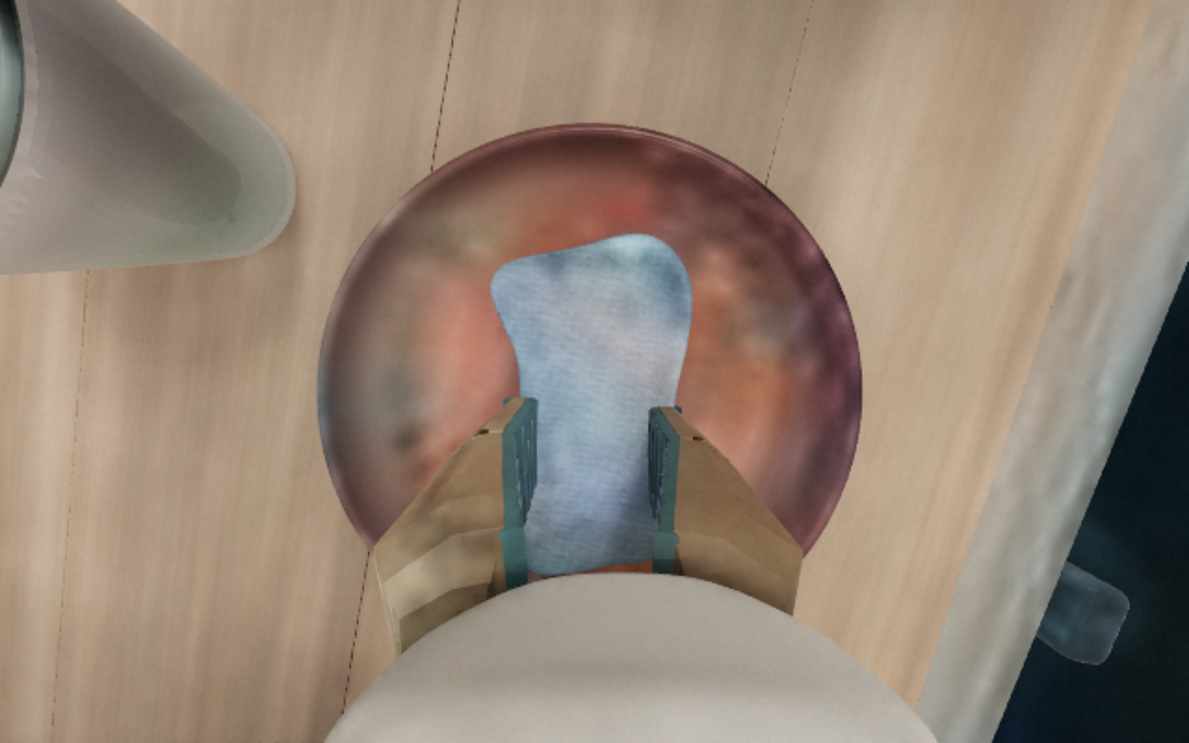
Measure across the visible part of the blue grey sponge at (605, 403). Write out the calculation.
Actual span ≈ 12.0 cm
Opposite edges: (585, 245), (627, 564)
Span in pixels = √((627 - 585)² + (564 - 245)²) = 322 px
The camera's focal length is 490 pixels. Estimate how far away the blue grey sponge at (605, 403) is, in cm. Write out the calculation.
Depth = focal length · actual span / span in pixels = 490 · 12.0 / 322 = 18.3 cm
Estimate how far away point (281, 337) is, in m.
0.230
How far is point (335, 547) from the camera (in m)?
0.245
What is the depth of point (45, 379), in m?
0.232
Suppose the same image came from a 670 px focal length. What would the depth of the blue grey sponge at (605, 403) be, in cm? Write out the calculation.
Depth = focal length · actual span / span in pixels = 670 · 12.0 / 322 = 25.0 cm
